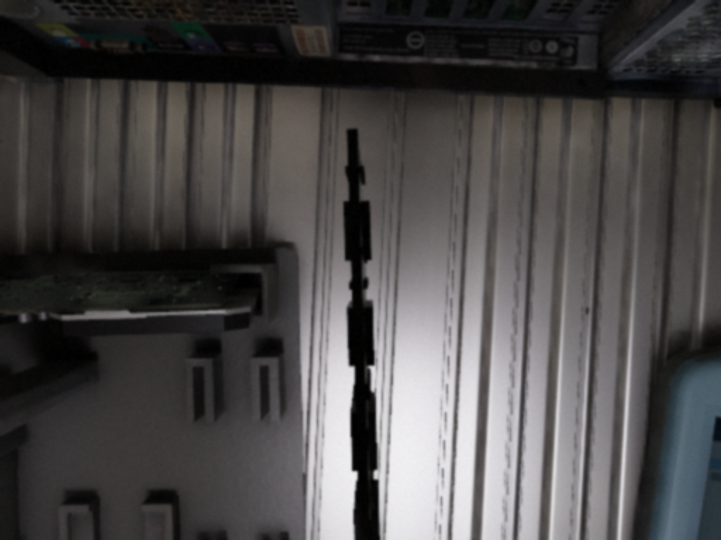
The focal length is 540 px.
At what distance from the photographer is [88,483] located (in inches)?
12.46

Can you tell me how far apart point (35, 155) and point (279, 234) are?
0.153m

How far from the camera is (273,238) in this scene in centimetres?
32.0

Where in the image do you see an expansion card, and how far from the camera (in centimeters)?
(158, 307), 24.2 centimeters

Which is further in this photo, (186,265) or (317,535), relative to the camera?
(317,535)

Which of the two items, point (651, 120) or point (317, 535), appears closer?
point (651, 120)

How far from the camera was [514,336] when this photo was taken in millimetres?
330

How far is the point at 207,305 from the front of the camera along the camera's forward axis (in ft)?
0.799

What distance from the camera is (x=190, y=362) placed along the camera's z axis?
29.2 centimetres

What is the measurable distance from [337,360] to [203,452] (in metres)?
0.094

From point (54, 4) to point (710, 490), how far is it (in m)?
0.410

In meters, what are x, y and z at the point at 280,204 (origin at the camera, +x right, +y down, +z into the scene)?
(-0.047, -0.039, 0.319)

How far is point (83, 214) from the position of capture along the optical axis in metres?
0.322

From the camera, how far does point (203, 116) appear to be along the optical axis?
1.047 ft

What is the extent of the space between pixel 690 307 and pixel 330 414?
0.724 feet

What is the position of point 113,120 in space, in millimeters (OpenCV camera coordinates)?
(-147, -89, 320)

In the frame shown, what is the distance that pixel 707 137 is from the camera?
1.032ft

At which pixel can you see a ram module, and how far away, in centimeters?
[359, 412], 6.7 centimeters

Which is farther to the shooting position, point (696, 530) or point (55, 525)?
point (55, 525)
